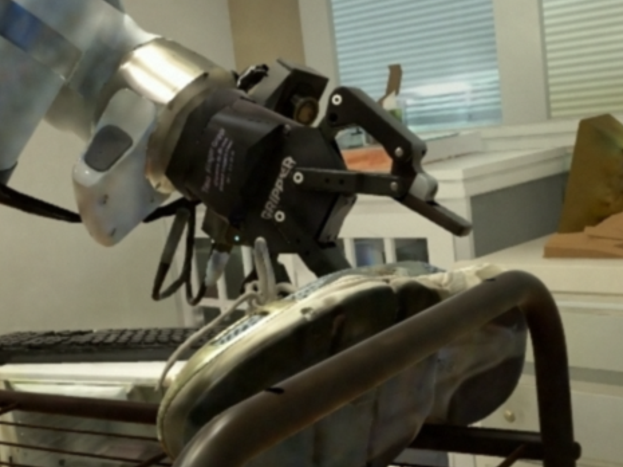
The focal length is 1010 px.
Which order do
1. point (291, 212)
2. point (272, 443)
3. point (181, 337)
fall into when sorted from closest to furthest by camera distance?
point (272, 443), point (291, 212), point (181, 337)

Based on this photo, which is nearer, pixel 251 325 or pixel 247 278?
pixel 251 325

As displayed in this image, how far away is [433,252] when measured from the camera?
2.471m

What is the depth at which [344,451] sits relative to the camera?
1.431 feet

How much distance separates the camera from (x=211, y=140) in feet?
1.932

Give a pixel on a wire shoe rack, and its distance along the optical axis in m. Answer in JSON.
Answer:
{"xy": [428, 330], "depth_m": 0.373}

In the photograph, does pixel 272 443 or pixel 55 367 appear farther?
pixel 55 367

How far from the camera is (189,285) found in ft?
2.542

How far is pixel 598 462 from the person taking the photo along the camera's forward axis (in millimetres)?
2247

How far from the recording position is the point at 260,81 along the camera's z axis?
0.680 metres

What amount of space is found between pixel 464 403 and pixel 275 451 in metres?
0.168

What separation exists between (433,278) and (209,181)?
0.490 feet

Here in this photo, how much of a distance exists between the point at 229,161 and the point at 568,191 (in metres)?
1.907

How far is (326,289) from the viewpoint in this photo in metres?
0.432

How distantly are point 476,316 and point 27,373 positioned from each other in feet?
3.243

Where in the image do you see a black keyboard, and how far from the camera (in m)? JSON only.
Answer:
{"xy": [36, 350], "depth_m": 1.310}

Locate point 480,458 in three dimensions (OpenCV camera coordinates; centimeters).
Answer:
(41.0, 54.6, 247.2)

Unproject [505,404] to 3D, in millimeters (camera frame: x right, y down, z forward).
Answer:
(453, 400, 2386)

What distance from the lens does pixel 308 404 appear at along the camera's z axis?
304mm
